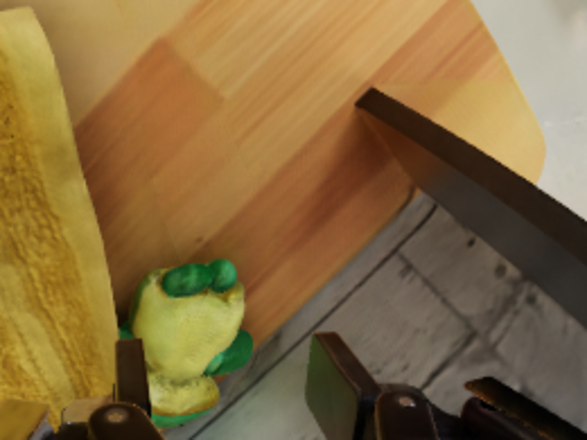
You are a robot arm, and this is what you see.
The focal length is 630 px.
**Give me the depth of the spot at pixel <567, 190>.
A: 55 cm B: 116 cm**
B: 116 cm

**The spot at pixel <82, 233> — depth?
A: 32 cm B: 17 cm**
B: 17 cm

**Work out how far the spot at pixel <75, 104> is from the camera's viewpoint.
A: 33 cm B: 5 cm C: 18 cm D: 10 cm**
C: 18 cm

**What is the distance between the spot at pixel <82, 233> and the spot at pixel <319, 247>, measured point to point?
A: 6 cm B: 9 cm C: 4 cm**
B: 9 cm

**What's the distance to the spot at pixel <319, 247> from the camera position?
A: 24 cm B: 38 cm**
A: 24 cm

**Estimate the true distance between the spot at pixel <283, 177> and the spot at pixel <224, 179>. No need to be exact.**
2 cm

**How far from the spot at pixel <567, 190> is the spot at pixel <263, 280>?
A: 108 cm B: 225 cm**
A: 108 cm

